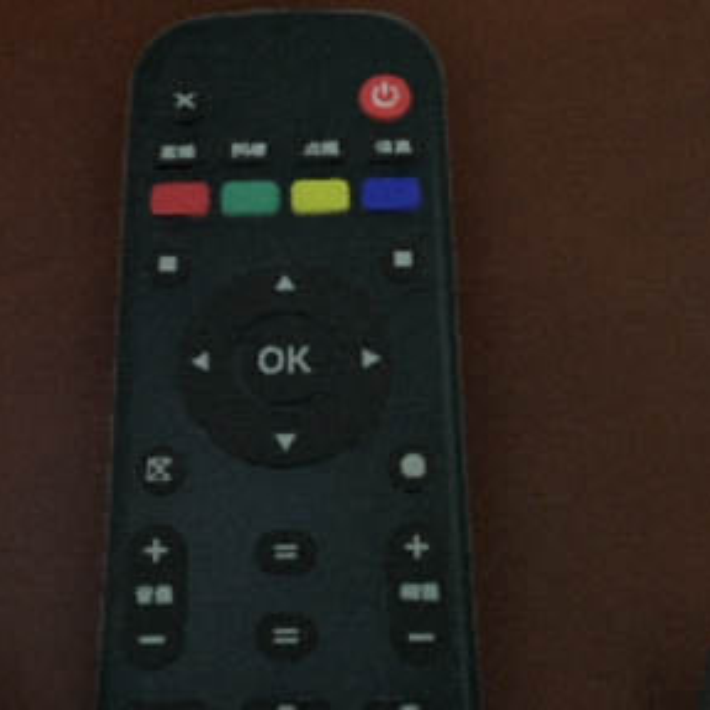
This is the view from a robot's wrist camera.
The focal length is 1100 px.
Q: Camera view: pixel (161, 159) left or right of the gripper?
A: Left
Q: Camera view: pixel (151, 393) left or right of the gripper?
A: Left
Q: Camera view: pixel (149, 696) left or right of the gripper?
A: Left
Q: side-to-side offset of the black remote control located at (292, 526) from fingertips
A: Left: 0.003 m
Q: For alignment with the black remote control located at (292, 526), how much vertical motion in the tool frame does the gripper need?
A: Up: 0.005 m
